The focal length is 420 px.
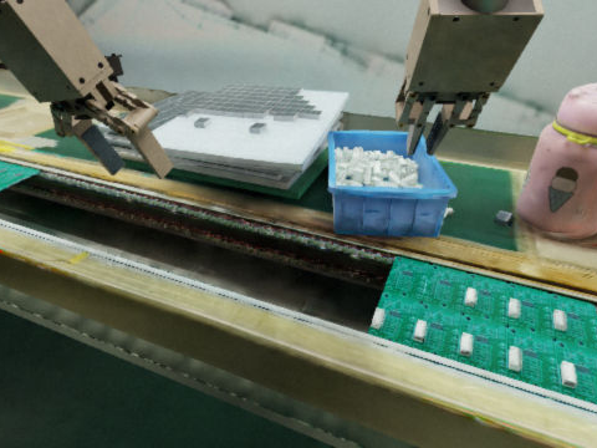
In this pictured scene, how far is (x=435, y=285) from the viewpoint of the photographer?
16.50 inches

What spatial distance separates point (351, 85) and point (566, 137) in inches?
68.94

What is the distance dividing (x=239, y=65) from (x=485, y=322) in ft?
7.091

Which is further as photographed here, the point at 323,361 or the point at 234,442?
the point at 234,442

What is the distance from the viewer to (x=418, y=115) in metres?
0.425

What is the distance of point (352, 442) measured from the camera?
14.92 inches

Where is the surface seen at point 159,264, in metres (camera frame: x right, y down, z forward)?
(-0.208, 0.060, 0.618)

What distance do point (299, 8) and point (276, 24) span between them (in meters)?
0.140

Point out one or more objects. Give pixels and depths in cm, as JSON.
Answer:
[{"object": "pink water bottle", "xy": [585, 199], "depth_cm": 44.8}, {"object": "conveyor rails", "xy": [460, 412], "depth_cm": 29.8}, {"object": "white foam sheet", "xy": [230, 146], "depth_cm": 50.3}, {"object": "green circuit board", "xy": [540, 359], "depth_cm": 34.7}]

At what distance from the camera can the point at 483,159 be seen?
65.3 centimetres

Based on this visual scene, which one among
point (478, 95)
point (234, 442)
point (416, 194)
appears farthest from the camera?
point (234, 442)

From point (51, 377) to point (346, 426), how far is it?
3.649 ft

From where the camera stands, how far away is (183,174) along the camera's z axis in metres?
0.603

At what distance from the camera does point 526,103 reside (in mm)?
1843

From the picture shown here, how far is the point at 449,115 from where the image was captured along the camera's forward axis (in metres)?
0.434

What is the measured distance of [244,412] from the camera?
1.106 metres

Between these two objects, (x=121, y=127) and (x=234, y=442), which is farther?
(x=234, y=442)

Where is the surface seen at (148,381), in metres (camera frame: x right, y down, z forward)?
(-0.429, 0.449, 1.180)
